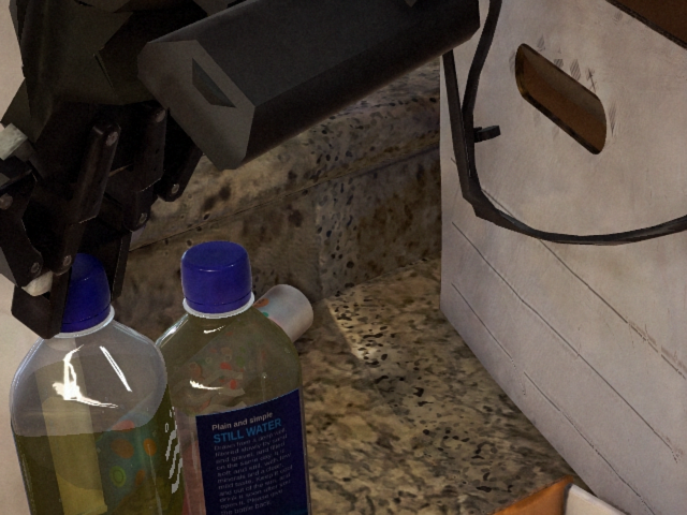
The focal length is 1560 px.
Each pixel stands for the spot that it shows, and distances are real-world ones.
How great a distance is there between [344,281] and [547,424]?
0.716 feet

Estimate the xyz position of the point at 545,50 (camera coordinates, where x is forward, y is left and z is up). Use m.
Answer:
(0.767, -0.100, 0.102)

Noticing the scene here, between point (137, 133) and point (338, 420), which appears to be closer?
point (137, 133)

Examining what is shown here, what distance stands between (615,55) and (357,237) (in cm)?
34.3

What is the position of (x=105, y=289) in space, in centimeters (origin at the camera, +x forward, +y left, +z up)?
(61.7, 9.4, -1.3)

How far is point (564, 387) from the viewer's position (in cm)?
82.1

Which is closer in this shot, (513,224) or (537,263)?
(513,224)

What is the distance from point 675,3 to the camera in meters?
0.945

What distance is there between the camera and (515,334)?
2.849 ft

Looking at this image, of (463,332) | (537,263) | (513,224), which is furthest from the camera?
(463,332)

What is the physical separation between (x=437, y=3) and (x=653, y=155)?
0.197 m

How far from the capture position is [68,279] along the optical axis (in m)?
0.594

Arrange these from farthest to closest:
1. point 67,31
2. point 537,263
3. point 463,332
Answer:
point 463,332
point 537,263
point 67,31

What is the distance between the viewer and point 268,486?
69.1 cm

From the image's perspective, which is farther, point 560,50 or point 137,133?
point 560,50

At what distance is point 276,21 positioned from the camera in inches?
18.57

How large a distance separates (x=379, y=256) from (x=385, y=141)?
87 millimetres

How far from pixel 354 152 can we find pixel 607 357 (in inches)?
10.46

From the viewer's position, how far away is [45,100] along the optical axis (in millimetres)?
524

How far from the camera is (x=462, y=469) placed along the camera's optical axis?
830 mm

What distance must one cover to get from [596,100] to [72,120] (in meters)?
0.288

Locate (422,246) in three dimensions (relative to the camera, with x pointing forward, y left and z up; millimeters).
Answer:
(1054, -53, 8)

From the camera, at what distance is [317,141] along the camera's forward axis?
0.959 m
